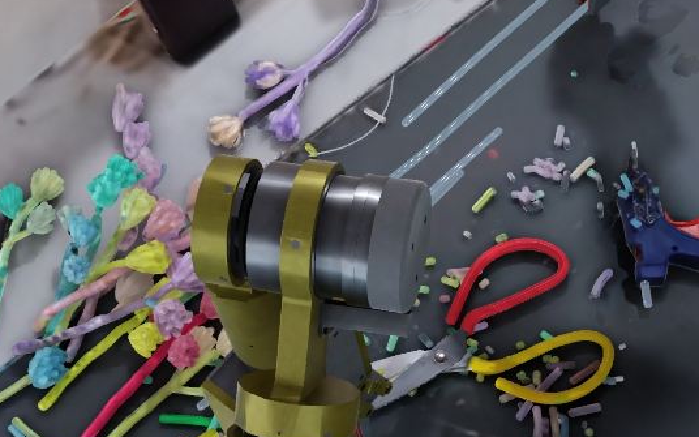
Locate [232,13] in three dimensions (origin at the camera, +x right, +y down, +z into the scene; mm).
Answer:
(-110, -193, 1410)

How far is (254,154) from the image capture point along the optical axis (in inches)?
52.45

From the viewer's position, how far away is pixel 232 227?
27.52 inches

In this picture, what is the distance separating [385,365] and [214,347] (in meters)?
0.146

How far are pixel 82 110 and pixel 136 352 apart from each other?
254 millimetres

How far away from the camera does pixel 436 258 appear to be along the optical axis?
126.7 cm

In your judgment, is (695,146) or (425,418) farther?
(695,146)

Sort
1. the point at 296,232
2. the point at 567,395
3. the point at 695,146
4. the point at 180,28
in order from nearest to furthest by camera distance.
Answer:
the point at 296,232
the point at 567,395
the point at 695,146
the point at 180,28

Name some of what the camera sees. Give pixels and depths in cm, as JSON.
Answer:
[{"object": "black phone", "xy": [180, 13], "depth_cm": 137.2}, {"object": "hot glue stick", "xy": [423, 151], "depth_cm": 128.5}, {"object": "scissors", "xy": [451, 360], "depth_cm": 120.8}, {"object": "flower sprig", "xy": [159, 395], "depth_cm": 122.4}]

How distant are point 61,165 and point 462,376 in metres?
0.416

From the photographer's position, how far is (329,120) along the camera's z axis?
1.344 meters

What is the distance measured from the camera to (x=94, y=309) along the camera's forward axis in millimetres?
1259

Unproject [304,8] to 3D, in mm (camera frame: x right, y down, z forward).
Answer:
(-42, -197, 1407)

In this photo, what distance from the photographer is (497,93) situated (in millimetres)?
1344

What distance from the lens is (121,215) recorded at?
1240 mm

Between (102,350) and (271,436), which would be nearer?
(271,436)

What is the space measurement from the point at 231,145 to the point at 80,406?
26.4cm

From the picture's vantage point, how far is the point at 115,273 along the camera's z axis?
1251 millimetres
